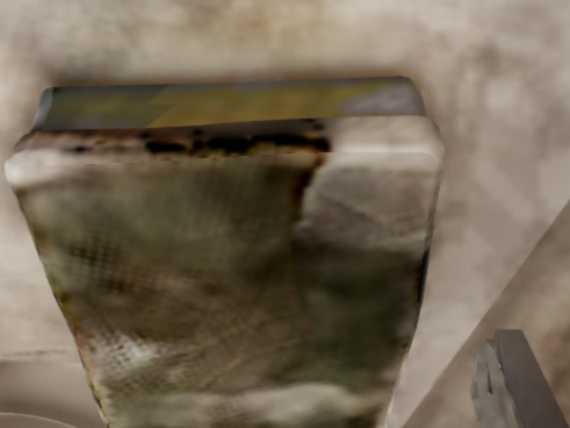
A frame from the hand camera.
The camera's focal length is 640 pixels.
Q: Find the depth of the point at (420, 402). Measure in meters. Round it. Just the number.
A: 0.19
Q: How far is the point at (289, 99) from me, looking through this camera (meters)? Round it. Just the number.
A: 0.10
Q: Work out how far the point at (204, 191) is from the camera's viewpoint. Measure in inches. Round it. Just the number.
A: 4
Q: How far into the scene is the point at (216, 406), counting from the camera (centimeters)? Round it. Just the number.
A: 14
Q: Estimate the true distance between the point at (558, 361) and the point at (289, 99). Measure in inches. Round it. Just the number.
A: 4
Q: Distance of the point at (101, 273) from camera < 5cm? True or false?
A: False.
